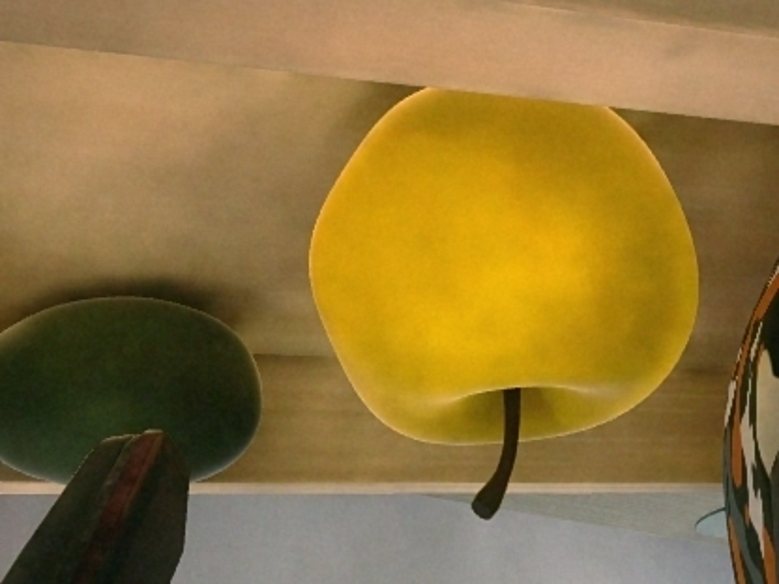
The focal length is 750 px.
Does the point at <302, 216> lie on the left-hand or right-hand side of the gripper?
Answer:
left
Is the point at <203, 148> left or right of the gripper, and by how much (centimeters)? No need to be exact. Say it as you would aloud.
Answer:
left by seven centimetres
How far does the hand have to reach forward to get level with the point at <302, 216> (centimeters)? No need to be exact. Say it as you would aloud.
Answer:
ten centimetres
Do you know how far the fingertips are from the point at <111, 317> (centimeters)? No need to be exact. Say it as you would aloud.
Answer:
fifteen centimetres
